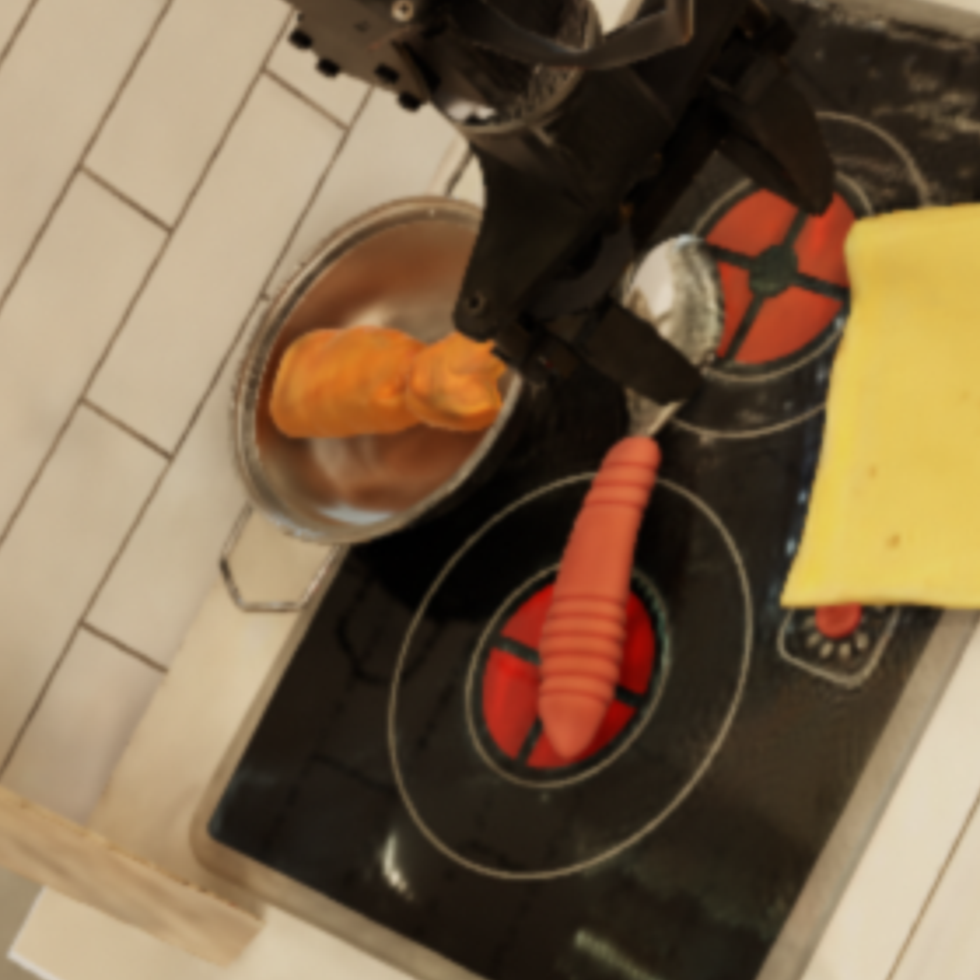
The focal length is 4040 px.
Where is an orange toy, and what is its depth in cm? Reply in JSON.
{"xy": [372, 369], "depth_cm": 105.0}
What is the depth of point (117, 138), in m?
1.028
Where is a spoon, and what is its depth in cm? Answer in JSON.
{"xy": [593, 603], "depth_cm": 99.0}
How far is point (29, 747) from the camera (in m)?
1.056
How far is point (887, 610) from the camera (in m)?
0.962
